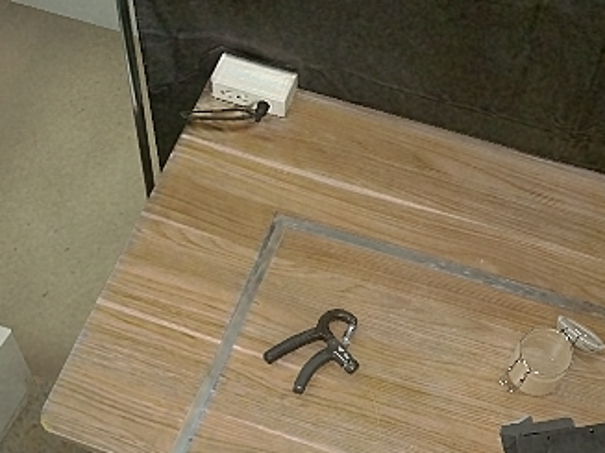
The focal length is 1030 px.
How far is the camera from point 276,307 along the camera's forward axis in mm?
1620

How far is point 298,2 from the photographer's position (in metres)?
1.659

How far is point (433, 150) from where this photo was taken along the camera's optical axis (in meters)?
1.791

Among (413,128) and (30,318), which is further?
(30,318)

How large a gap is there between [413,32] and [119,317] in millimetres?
646

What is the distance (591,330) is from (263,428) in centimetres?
53.5

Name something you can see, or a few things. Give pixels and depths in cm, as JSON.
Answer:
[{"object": "white power outlet box", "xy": [232, 73], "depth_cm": 180.3}, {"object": "black hand grip exerciser", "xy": [302, 378], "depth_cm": 153.5}, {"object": "clear container", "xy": [543, 368], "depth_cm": 157.9}]

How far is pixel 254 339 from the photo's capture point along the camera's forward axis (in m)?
1.590

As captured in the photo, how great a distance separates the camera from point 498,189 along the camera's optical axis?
69.07 inches

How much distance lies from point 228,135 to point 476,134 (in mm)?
430

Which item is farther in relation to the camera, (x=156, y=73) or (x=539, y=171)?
(x=156, y=73)

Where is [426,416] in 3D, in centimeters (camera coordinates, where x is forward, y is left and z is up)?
(153.7, -18.3, -28.2)

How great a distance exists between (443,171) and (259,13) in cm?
40.8

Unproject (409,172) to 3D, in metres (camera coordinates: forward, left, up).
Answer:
(1.765, -0.182, 0.091)

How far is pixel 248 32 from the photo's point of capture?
1757 mm

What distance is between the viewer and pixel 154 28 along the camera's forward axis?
1799 mm

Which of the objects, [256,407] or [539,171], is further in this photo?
[539,171]

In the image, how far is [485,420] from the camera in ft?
5.045
